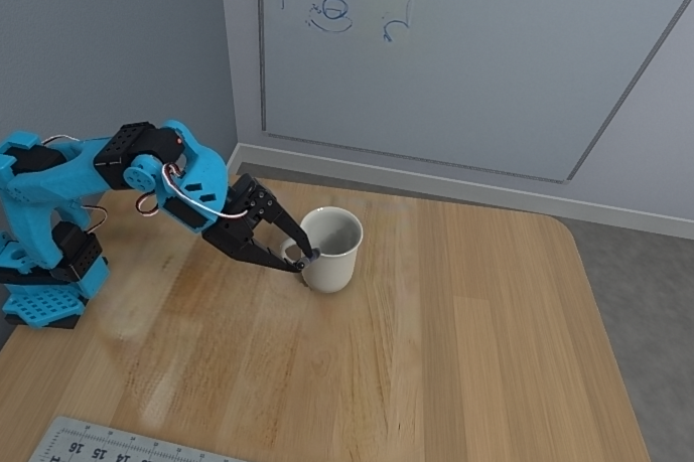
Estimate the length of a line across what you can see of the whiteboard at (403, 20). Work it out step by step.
Real span ≈ 120.1 cm
Edge pixels: (257, 1), (655, 54)
Span in the image = √((655 − 257)² + (54 − 1)²) = 402 px
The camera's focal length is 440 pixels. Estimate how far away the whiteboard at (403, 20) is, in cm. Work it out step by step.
Depth = focal length × real span / span in the image = 440 × 120.1 / 402 = 131.5 cm
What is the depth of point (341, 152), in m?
1.764
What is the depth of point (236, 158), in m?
1.775
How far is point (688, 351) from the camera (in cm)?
143.7
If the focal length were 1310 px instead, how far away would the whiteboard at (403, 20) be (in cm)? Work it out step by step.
Depth = focal length × real span / span in the image = 1310 × 120.1 / 402 = 391.4 cm
